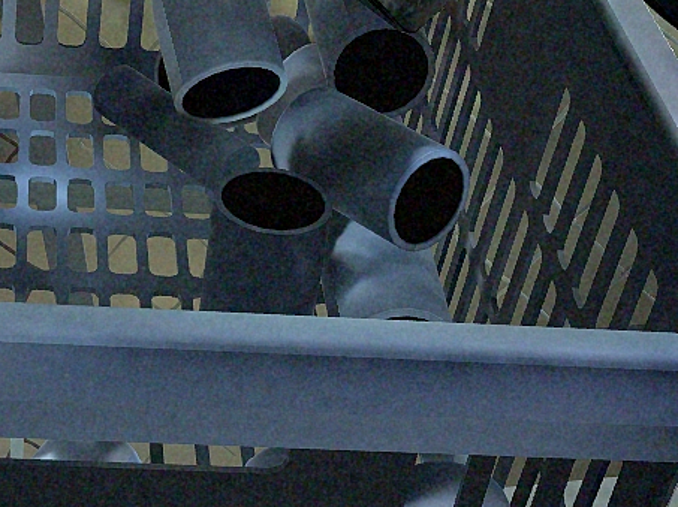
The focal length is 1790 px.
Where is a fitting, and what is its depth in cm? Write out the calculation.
Pixel: (340, 151)
Edges: (281, 113), (457, 218)
Span in pixels = sqrt((457 - 281)^2 + (218 - 113)^2) = 205 px
Physical span: about 7.4 cm
Distance from the camera = focal length * physical span / span in pixels = 1790 * 7.4 / 205 = 64.6 cm
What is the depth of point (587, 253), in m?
0.51
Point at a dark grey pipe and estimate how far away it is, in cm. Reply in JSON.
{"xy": [213, 148], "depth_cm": 71.1}
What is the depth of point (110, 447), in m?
0.54
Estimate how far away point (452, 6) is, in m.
0.66
